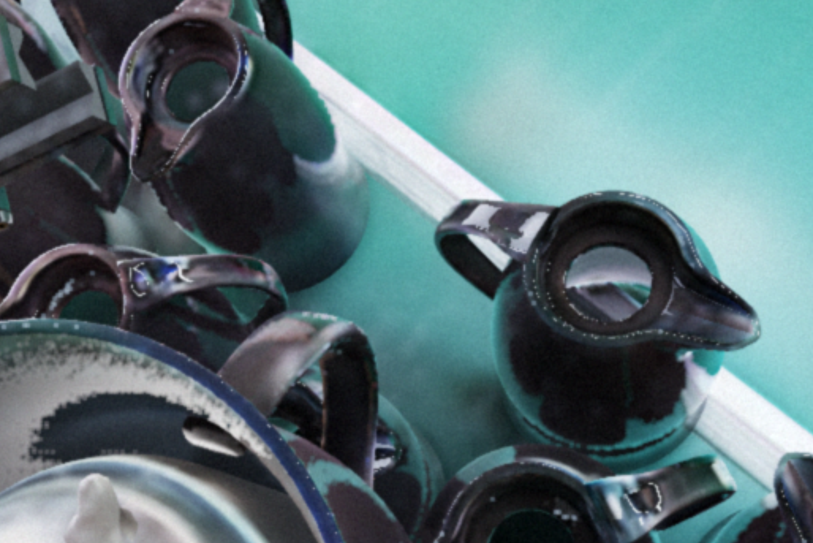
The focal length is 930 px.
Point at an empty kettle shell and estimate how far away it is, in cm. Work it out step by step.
Location: (285, 157)
Edge pixels: (149, 185), (327, 105)
Apparent size = sqrt((327 - 149)**2 + (185 - 105)**2) = 195 px
True size ~ 11.9 cm
Depth = focal length * true size / apparent size = 930 * 11.9 / 195 = 56.8 cm
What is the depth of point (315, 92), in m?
0.570
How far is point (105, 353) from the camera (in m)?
0.167
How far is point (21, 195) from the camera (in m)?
0.553
